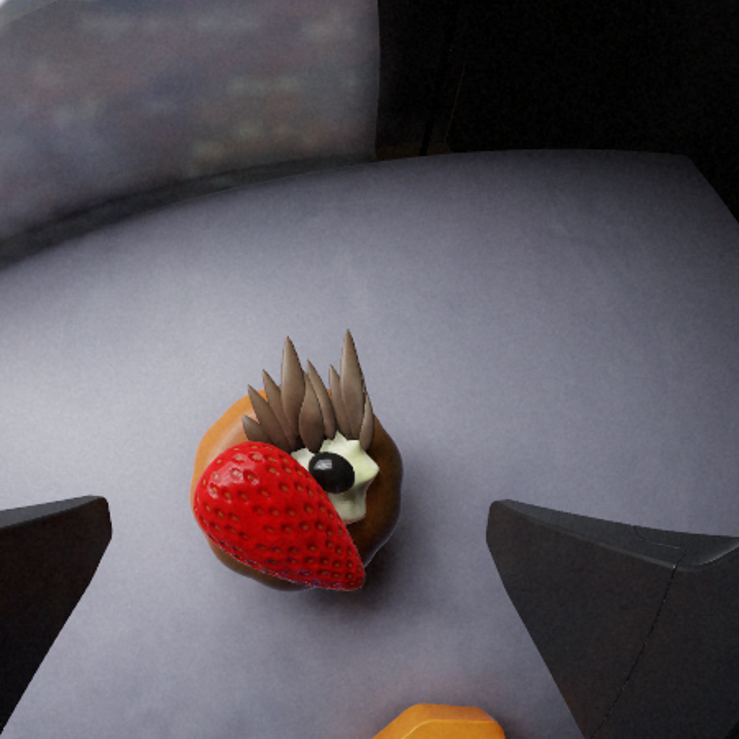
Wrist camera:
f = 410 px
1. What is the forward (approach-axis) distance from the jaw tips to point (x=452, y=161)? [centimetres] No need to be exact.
13
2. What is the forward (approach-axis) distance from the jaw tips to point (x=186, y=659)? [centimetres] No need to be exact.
2
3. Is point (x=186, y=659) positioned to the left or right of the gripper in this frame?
left
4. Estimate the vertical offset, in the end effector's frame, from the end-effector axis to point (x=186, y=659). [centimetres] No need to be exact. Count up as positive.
-7
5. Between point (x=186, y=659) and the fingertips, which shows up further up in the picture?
The fingertips.
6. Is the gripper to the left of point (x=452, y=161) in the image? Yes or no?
Yes.
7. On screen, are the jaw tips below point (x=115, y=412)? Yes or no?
Yes.
